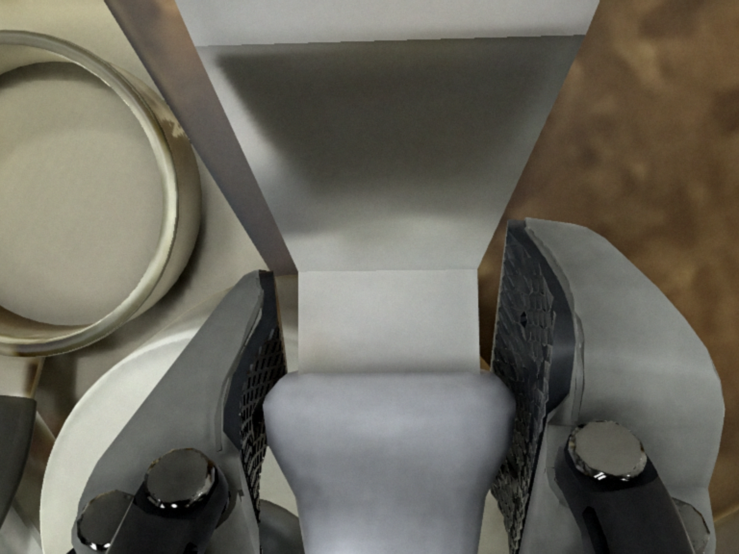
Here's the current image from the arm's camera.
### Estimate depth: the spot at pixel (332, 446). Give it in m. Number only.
0.098

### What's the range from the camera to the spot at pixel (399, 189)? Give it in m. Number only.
0.122

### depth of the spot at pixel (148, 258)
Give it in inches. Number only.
10.6

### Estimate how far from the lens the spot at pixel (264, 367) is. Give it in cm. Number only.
11.2

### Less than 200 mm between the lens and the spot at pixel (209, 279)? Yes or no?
No.

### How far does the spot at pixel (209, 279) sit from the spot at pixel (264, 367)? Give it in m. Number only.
0.165

